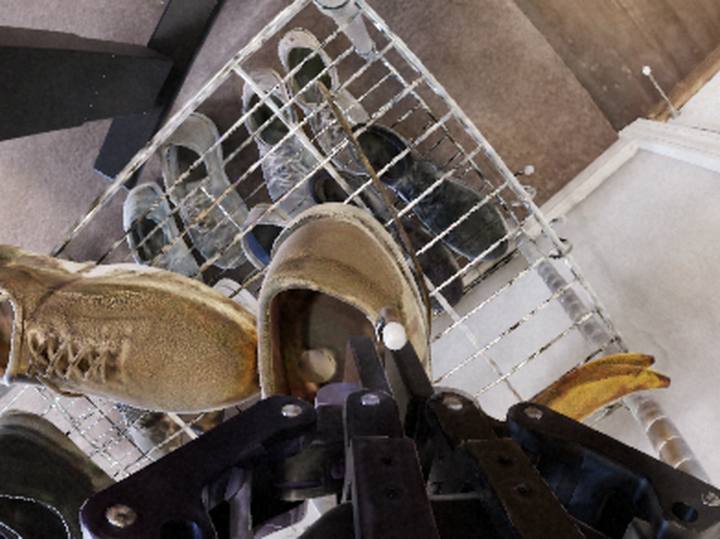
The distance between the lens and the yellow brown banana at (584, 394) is fourteen inches.
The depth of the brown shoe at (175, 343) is fourteen inches.
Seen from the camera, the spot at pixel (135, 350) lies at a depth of thirteen inches.
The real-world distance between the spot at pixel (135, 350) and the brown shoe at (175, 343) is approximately one inch.
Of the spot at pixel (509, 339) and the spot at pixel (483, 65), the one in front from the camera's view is the spot at pixel (509, 339).
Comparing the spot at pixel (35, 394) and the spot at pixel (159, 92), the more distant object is the spot at pixel (35, 394).
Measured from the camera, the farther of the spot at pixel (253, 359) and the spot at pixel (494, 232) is the spot at pixel (494, 232).
